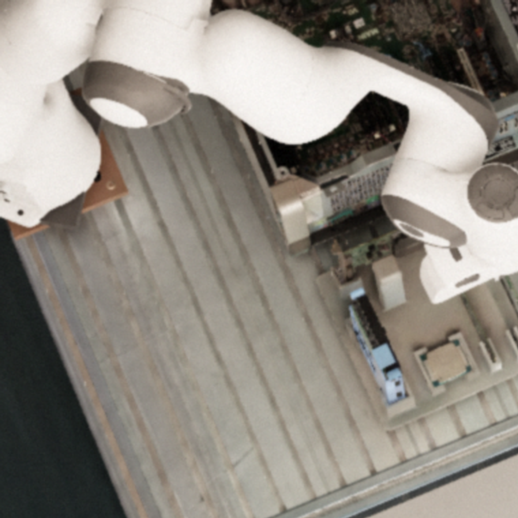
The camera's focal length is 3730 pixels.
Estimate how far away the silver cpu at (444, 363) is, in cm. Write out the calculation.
Actual size: about 5.1 cm
Edge pixels: (428, 372), (464, 354)
Size in pixels = sqrt((464 - 428)^2 + (372 - 354)^2) = 40 px
Depth = focal length * actual size / size in pixels = 3730 * 5.1 / 40 = 475.6 cm
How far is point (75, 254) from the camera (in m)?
4.67
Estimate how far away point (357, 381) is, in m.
4.62
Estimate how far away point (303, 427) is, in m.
4.61
